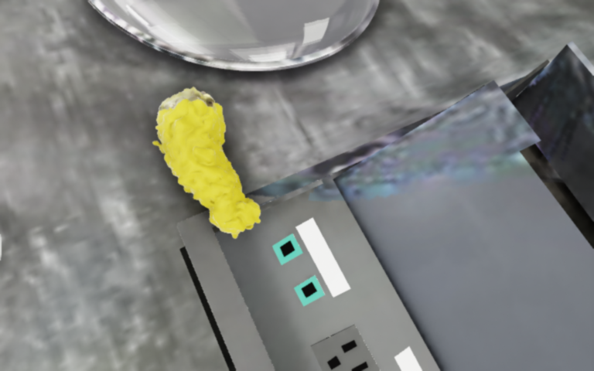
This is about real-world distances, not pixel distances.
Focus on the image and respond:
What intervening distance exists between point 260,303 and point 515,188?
15.0 centimetres

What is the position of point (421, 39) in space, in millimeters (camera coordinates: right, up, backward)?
(108, 128, -250)

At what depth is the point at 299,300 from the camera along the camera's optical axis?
17.4 centimetres

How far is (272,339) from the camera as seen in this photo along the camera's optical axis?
17.1 cm

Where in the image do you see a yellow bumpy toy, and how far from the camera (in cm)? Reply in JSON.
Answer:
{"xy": [199, 131], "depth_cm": 14.6}

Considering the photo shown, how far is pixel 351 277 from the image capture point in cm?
17.4

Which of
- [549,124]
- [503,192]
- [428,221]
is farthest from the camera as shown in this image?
[549,124]

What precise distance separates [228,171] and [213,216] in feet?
0.08

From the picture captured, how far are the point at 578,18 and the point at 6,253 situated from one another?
1.708 ft

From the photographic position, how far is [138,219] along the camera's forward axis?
6.22 inches

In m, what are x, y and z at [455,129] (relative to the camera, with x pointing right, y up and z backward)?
(0.082, 0.029, -0.148)

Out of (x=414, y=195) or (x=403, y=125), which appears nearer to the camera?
(x=414, y=195)

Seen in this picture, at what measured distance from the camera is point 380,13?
0.821 feet

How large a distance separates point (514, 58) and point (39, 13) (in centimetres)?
37.8

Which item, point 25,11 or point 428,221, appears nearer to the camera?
point 428,221

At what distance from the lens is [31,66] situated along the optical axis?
0.574 feet

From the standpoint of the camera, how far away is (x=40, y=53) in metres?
0.18

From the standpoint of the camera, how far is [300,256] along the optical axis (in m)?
0.18
